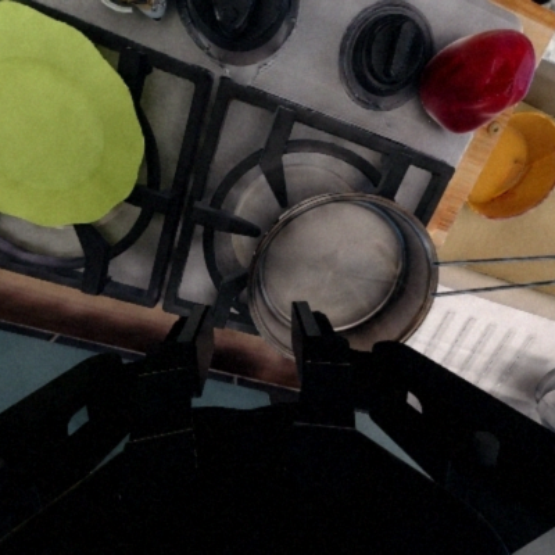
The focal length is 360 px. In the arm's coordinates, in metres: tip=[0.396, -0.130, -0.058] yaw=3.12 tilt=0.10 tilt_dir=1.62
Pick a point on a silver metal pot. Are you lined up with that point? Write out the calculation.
Silver metal pot: pixel (379, 242)
Going straight down, the gripper lands at: (252, 300)
Gap right in the image ~ 0.073 m
Gap up in the image ~ 0.020 m
Image right, in the arm's axes = (cos(yaw), sin(yaw)) = (cos(3.12), sin(3.12)) = (-1.000, 0.022)
Image up, in the arm's axes = (-sin(yaw), cos(yaw)) = (-0.022, -1.000)
Move = gap right * image right + gap up * image up = 0.073 * (-1.000, 0.022) + 0.020 * (-0.022, -1.000) = (-0.073, -0.018) m
Goal = tip + move = (0.396, -0.130) + (-0.073, -0.018) = (0.323, -0.148) m
Length of the move = sqrt((-0.073)**2 + (-0.018)**2) = 0.075 m
Lined up (within 0.02 m)? 0.075 >= 0.02, so no
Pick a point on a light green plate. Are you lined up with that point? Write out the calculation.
Light green plate: pixel (53, 133)
Going straight down, the gripper lands at: (252, 300)
Gap right in the image ~ -0.089 m
Gap up in the image ~ 0.079 m
Image right, in the arm's axes = (cos(yaw), sin(yaw)) = (cos(3.12), sin(3.12)) = (-1.000, 0.022)
Image up, in the arm's axes = (-sin(yaw), cos(yaw)) = (-0.022, -1.000)
Move = gap right * image right + gap up * image up = -0.089 * (-1.000, 0.022) + 0.079 * (-0.022, -1.000) = (0.087, -0.081) m
Goal = tip + move = (0.396, -0.130) + (0.087, -0.081) = (0.483, -0.211) m
Length of the move = sqrt(0.087**2 + (-0.081)**2) = 0.119 m
Lined up (within 0.02 m)? 0.119 >= 0.02, so no
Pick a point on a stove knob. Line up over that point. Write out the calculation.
Stove knob: pixel (390, 57)
Going straight down, the gripper lands at: (252, 300)
Gap right in the image ~ 0.069 m
Gap up in the image ~ 0.110 m
Image right, in the arm's axes = (cos(yaw), sin(yaw)) = (cos(3.12), sin(3.12)) = (-1.000, 0.022)
Image up, in the arm's axes = (-sin(yaw), cos(yaw)) = (-0.022, -1.000)
Move = gap right * image right + gap up * image up = 0.069 * (-1.000, 0.022) + 0.110 * (-0.022, -1.000) = (-0.071, -0.108) m
Goal = tip + move = (0.396, -0.130) + (-0.071, -0.108) = (0.325, -0.238) m
Length of the move = sqrt((-0.071)**2 + (-0.108)**2) = 0.129 m
Lined up before the move (within 0.02 m)? 0.129 >= 0.02, so no
